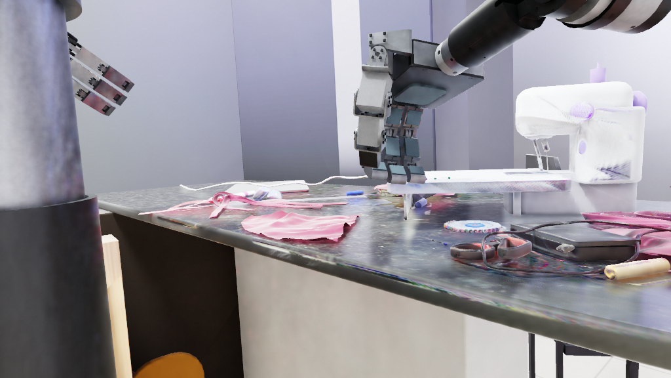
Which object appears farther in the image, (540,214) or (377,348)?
(377,348)

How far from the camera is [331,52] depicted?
1.610 m

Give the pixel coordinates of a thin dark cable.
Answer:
(593, 272)

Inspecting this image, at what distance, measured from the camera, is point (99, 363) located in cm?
39.0

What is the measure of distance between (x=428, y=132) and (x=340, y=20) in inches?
20.97

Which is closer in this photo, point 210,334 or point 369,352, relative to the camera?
point 369,352

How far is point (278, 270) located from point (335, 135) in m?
0.682

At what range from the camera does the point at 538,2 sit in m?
0.362

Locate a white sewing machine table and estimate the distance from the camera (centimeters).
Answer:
[544, 183], 61.8 centimeters

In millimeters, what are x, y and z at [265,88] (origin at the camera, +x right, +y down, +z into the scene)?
(-291, -415, 1767)

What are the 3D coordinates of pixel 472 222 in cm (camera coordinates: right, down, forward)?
(20.6, 5.1, 64.6)

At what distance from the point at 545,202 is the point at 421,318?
0.907ft

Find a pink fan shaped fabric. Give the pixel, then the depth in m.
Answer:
(267, 224), 0.723 m

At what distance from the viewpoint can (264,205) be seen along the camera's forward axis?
0.974 meters

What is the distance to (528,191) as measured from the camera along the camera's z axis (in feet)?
2.048

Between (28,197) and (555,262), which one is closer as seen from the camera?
(28,197)

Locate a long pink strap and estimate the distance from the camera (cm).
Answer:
(238,197), 101.0 cm

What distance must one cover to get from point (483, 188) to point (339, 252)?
0.846ft

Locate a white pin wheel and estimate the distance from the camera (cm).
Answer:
[489, 227], 60.3 cm

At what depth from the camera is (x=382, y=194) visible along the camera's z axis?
105.4cm

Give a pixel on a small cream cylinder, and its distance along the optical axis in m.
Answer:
[660,264], 0.384 m

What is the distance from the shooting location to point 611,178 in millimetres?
643

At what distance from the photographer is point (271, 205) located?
0.960 meters
